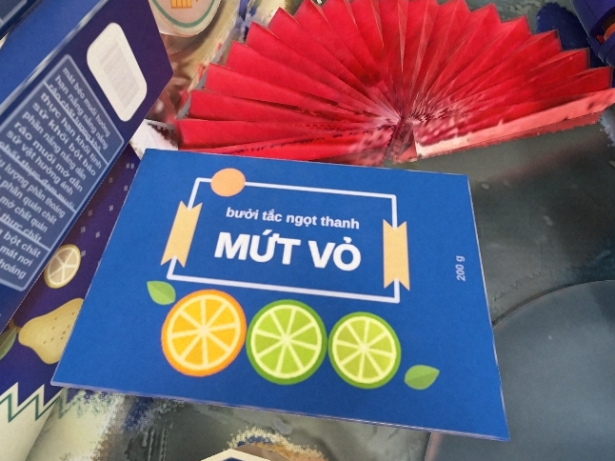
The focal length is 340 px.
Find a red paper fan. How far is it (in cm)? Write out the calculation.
Location: (431, 67)
Edges: (206, 75), (613, 68)
Size in the image = sqrt((613 - 206)**2 + (75 - 68)**2) = 407 px
Physical size ~ 27.3 cm
Depth = focal length * physical size / size in the image = 340 * 27.3 / 407 = 22.8 cm
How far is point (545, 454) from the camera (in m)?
0.137
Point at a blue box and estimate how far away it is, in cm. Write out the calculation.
Location: (206, 260)
Edges: (99, 260), (489, 308)
Size in the image = sqrt((489 - 99)**2 + (308 - 260)**2) = 393 px
Physical size ~ 13.9 cm
Depth = focal length * physical size / size in the image = 340 * 13.9 / 393 = 12.0 cm
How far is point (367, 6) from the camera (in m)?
0.258
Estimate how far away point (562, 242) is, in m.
0.186
